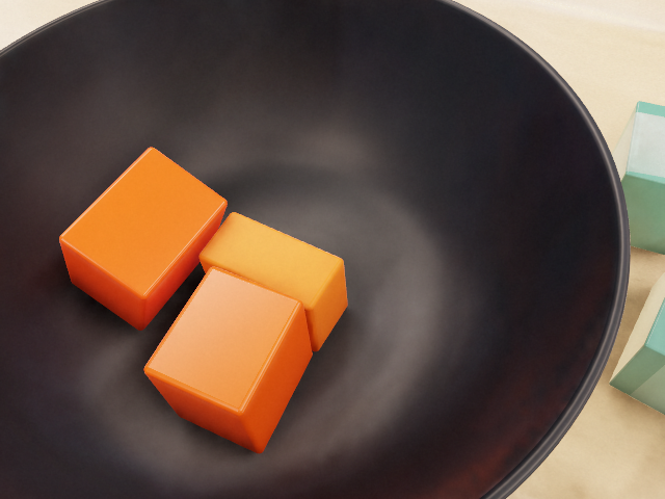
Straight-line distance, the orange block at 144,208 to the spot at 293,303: 4.9 centimetres.
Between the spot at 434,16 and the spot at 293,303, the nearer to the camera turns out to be the spot at 293,303.
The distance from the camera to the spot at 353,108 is 20.1 centimetres.
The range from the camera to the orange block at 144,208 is 15.8 centimetres.
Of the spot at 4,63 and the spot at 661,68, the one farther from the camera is the spot at 661,68.
